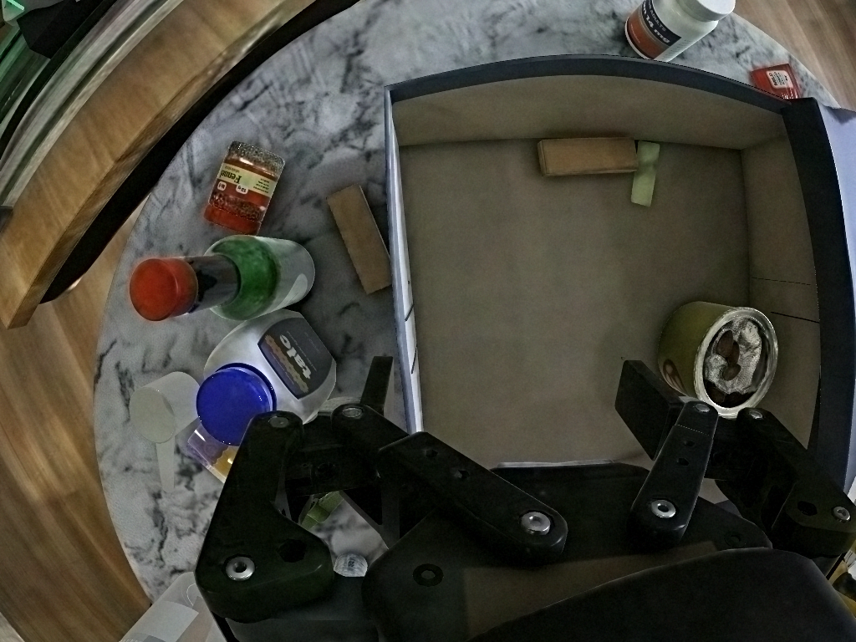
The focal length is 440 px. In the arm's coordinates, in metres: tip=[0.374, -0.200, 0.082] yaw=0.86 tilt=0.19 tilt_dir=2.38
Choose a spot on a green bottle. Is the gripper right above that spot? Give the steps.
Green bottle: at (274, 266)
Spot straight below the gripper: (465, 315)
Error right in the picture ≈ -0.113 m
Error up in the picture ≈ 0.036 m
Picture right, in the arm's axes = (cos(yaw), sin(yaw)) = (cos(0.86), sin(0.86)) = (0.652, 0.758)
Picture up, in the arm's axes = (-sin(yaw), cos(yaw)) = (-0.758, 0.652)
Move = error right × picture right + error up × picture up = -0.113 × (0.652, 0.758) + 0.036 × (-0.758, 0.652) = (-0.101, -0.062) m
Goal = tip + move = (0.374, -0.200) + (-0.101, -0.062) = (0.273, -0.262) m
Distance to move = √((-0.101)² + (-0.062)²) = 0.119 m
Lined up (within 0.02 m)? 0.119 ≥ 0.02, so no
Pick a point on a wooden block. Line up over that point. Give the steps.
Wooden block: at (606, 159)
Spot straight below the gripper: (465, 315)
Error right in the picture ≈ 0.101 m
Error up in the picture ≈ 0.121 m
Picture right, in the arm's axes = (cos(yaw), sin(yaw)) = (cos(0.86), sin(0.86)) = (0.652, 0.758)
Picture up, in the arm's axes = (-sin(yaw), cos(yaw)) = (-0.758, 0.652)
Move = error right × picture right + error up × picture up = 0.101 × (0.652, 0.758) + 0.121 × (-0.758, 0.652) = (-0.026, 0.155) m
Goal = tip + move = (0.374, -0.200) + (-0.026, 0.155) = (0.348, -0.045) m
Distance to move = √((-0.026)² + 0.155²) = 0.157 m
Lined up already (within 0.02 m)? 0.157 ≥ 0.02, so no
